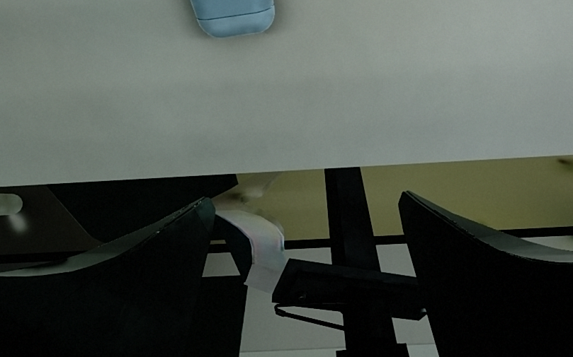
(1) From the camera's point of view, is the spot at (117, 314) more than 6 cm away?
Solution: yes
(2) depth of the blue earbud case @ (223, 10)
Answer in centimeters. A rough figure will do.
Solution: 18 cm
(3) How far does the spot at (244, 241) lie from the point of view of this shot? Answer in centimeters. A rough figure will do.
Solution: 49 cm
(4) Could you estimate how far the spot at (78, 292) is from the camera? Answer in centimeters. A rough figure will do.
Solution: 7 cm
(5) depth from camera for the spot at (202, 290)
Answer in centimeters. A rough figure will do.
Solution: 83 cm
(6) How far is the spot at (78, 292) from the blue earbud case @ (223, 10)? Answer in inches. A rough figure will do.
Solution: 6 in
